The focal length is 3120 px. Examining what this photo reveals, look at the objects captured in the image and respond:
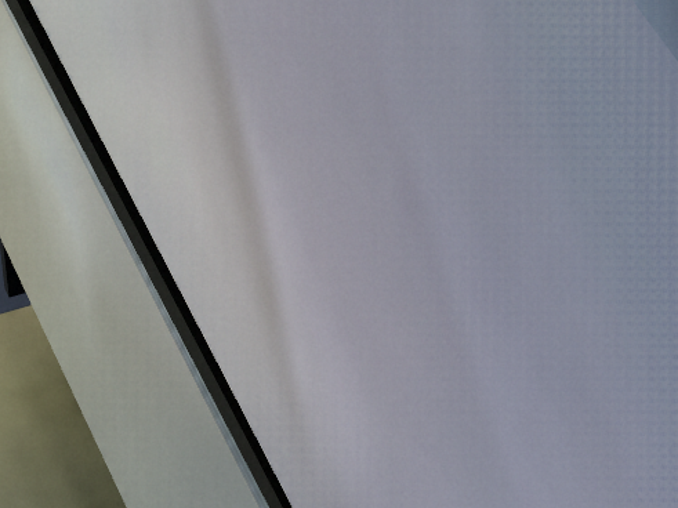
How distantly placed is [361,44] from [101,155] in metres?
0.231

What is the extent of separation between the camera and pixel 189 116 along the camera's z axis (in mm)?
659

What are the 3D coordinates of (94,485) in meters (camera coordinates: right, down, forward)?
(-0.083, 0.079, 1.065)

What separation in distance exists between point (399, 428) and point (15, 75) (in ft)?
0.933

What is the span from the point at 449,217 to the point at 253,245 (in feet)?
0.437

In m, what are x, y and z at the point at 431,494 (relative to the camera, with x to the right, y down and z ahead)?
(0.017, 0.043, 0.561)

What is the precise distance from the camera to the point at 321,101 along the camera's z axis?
562 millimetres

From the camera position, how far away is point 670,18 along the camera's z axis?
398 millimetres

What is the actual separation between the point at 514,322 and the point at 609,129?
6.8 centimetres

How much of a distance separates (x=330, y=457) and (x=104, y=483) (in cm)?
45.1

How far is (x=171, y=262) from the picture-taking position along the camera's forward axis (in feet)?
2.338

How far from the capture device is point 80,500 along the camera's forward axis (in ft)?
3.478

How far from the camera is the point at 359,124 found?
54.3cm

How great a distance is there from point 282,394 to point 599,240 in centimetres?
21.0

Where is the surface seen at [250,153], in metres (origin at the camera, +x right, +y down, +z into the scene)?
(-0.018, -0.020, 0.619)

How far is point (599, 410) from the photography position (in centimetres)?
46.3

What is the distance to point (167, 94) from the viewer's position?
67.3 cm

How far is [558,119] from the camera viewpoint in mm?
448
